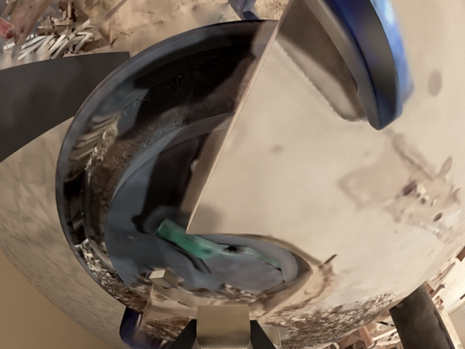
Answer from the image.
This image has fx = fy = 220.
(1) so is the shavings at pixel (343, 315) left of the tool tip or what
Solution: no
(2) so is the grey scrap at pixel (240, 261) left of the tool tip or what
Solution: no
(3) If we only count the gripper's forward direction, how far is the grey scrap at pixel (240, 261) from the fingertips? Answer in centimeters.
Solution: Looks like 4.1 cm.
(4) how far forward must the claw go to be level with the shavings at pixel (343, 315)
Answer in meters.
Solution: 0.063 m.
